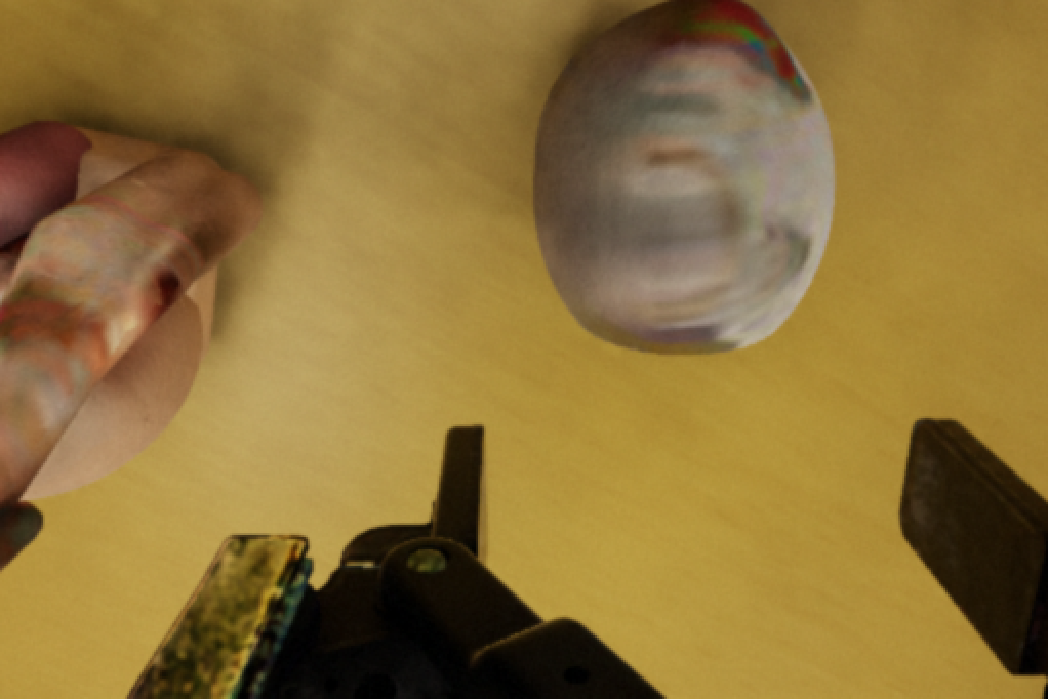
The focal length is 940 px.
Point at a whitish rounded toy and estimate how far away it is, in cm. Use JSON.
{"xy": [737, 162], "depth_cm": 16.8}
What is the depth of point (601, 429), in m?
0.294
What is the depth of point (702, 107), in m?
0.168
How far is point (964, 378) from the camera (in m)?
0.282
